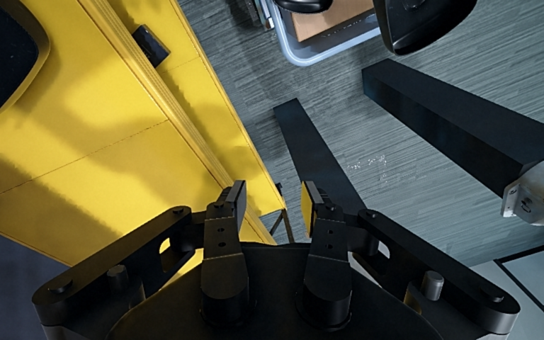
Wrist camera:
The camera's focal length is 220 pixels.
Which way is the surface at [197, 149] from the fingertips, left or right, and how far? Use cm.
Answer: Around 14.8 cm to the left.
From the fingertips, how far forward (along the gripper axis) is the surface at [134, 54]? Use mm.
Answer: Around 231 mm forward.
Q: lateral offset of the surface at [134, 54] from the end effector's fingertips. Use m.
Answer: Roughly 0.210 m to the left.
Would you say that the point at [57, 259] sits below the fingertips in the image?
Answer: Yes.
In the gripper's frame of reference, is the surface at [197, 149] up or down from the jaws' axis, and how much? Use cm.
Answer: Go 2.9 cm down.
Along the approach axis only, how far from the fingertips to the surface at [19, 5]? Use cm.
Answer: The surface at [19, 5] is 16.7 cm ahead.
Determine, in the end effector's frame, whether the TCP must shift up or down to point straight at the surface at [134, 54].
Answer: You'd move up.
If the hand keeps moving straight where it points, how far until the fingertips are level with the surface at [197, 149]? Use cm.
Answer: 28.4 cm in the pointing direction.
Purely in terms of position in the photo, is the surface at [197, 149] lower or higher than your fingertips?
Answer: The surface at [197, 149] is higher in the photo.
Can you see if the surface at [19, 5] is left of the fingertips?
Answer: yes
